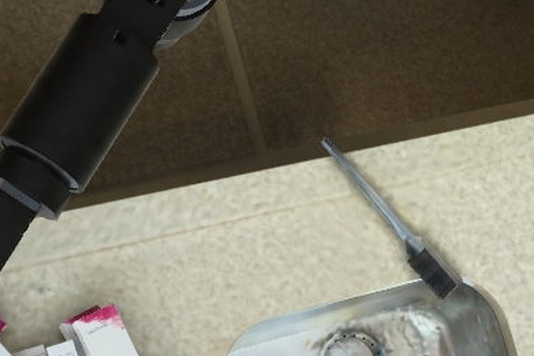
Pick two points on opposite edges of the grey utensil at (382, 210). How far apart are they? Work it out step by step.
Real span: about 24.9 cm
Opposite edges: (322, 140), (452, 291)
Span in pixels = sqrt((452 - 322)^2 + (291 - 140)^2) = 199 px
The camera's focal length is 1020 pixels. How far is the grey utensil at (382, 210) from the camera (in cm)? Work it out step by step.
Depth = focal length * real span / span in pixels = 1020 * 24.9 / 199 = 127.6 cm
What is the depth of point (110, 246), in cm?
116.1
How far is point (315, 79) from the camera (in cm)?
225.0
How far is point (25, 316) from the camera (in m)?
1.12
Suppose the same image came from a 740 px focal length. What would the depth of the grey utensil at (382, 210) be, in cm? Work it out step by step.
Depth = focal length * real span / span in pixels = 740 * 24.9 / 199 = 92.6 cm
